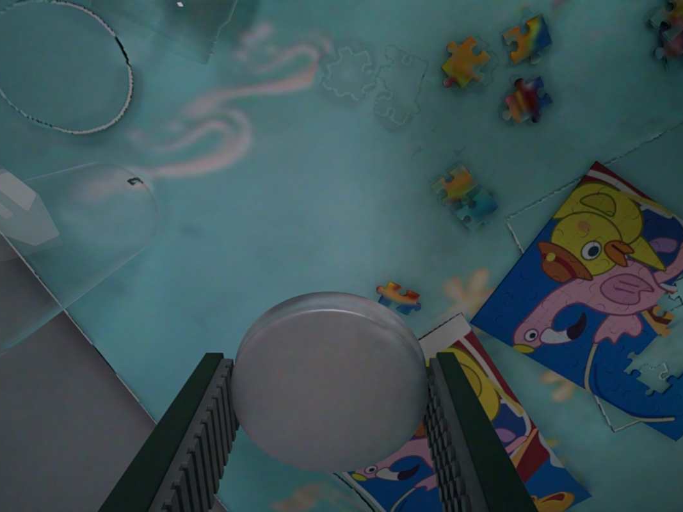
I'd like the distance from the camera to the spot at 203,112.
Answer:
It's about 21.0 centimetres away.
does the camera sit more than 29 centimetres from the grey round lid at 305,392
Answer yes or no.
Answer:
no
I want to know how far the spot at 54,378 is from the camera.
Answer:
Roughly 22.7 centimetres.
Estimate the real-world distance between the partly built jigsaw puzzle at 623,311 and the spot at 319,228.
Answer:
The distance is about 16.7 centimetres.
